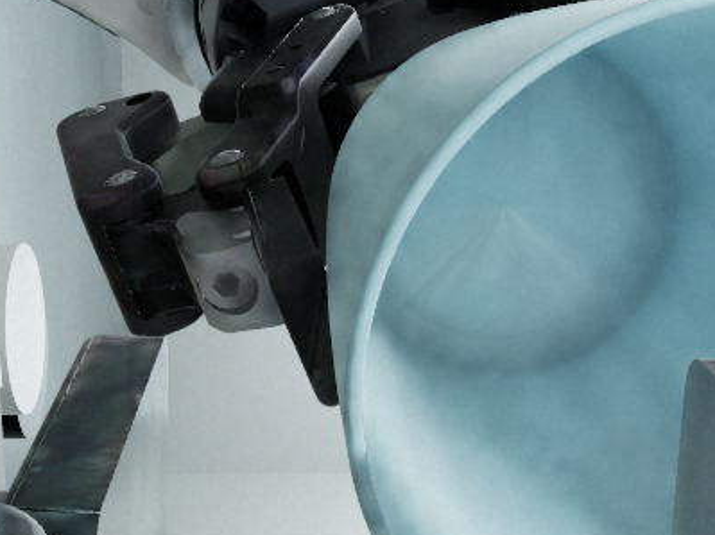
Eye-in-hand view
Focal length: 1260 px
The end effector reaches point <192, 229> with its fingertips after moving 1.2 inches left, 0.2 inches up and 3.0 inches forward.
The move that takes the tool tip to point <215, 61>, in its own frame, is 1.3 inches left, 0.8 inches up and 6.3 inches forward.
